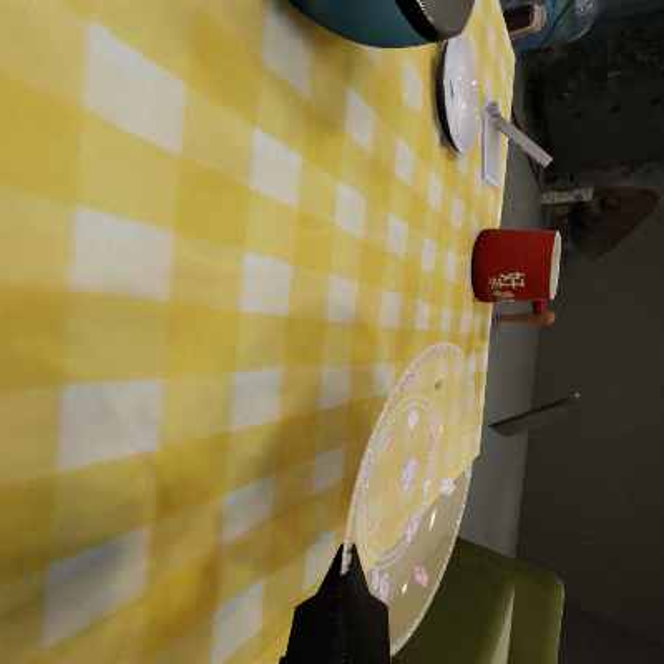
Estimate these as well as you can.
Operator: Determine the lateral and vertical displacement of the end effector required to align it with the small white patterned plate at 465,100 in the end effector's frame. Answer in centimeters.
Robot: Move the gripper 10.2 cm right and 26.5 cm up.
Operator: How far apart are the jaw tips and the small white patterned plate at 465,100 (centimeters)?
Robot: Estimated at 38.6 cm.
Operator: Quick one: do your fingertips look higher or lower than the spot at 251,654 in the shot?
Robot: The fingertips are higher in the shot.
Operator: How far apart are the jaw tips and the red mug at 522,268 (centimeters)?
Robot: Estimated at 34.5 cm.
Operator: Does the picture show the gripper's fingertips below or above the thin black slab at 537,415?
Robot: In the picture, the gripper's fingertips are below the thin black slab at 537,415.
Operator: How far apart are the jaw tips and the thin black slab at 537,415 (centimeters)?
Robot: Estimated at 30.2 cm.
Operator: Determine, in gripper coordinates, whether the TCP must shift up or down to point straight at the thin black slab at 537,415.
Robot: In the tool frame, pointing straight at the thin black slab at 537,415 requires the gripper to move down.
